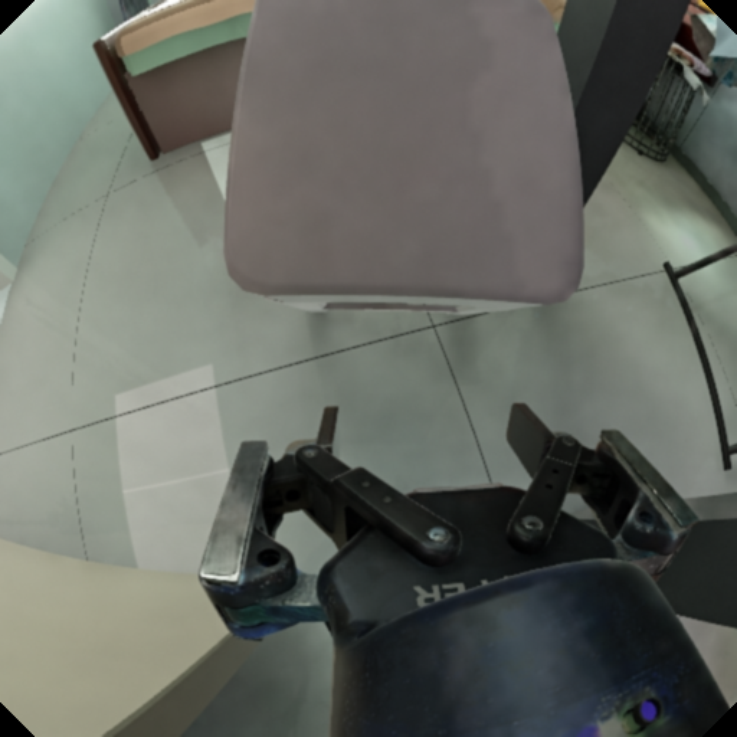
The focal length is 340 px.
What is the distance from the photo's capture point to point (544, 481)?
0.296 ft

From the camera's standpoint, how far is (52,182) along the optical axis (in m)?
0.90

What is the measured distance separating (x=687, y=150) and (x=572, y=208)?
1.78 metres

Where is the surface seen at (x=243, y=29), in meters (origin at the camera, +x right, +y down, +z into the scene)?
(-0.335, -0.911, 0.551)

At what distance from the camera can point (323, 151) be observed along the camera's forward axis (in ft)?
0.61

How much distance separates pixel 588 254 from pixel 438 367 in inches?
20.08

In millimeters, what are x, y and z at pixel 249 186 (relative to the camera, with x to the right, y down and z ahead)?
(-77, -118, 192)

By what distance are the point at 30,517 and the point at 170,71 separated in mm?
1237

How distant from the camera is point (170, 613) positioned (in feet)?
0.83

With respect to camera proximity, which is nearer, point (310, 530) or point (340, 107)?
point (340, 107)

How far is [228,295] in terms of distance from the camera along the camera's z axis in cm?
64.4

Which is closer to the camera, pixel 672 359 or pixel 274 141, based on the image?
pixel 274 141

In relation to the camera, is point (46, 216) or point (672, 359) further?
point (46, 216)

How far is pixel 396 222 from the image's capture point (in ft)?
0.65

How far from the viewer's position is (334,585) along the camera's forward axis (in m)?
0.07

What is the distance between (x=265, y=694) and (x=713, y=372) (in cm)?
123.9

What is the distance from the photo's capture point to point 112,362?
0.60 m

